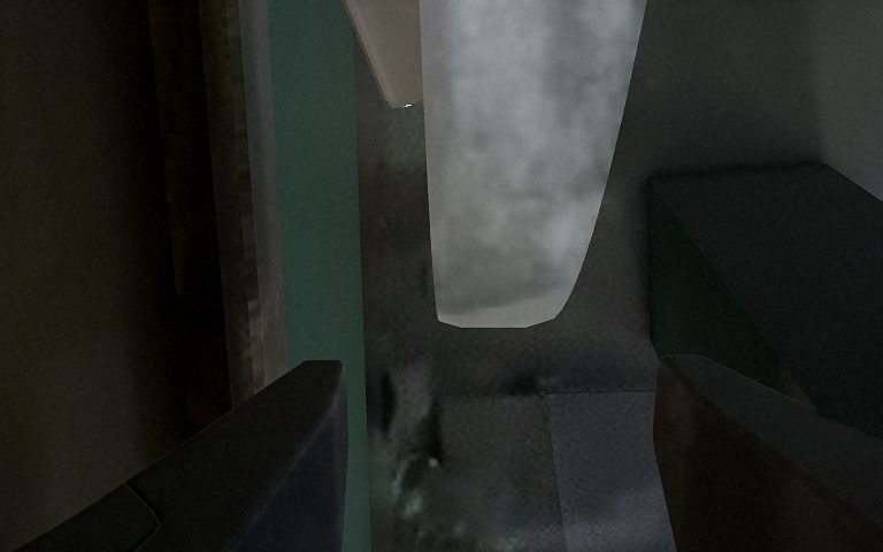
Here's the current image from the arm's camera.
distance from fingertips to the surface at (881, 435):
35 cm.
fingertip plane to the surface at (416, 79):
9 cm.
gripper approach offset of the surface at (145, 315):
18 cm.
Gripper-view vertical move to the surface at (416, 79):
Up.
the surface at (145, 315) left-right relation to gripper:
Left.
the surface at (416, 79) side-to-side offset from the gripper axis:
Left by 1 cm.
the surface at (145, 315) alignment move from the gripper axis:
Left by 9 cm, down by 7 cm.
